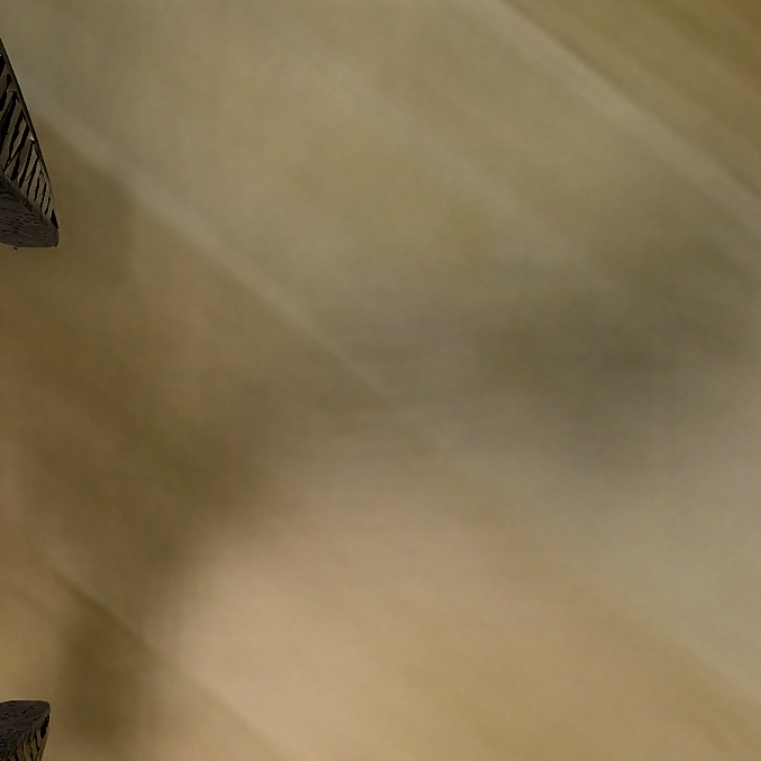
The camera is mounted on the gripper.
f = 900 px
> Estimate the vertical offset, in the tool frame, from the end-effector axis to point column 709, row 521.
down: 12 millimetres
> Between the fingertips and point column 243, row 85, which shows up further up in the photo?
point column 243, row 85
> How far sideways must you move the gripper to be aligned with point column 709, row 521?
right: 142 millimetres
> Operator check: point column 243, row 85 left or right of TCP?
right
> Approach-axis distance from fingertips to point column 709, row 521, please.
around 32 millimetres
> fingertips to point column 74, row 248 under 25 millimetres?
no
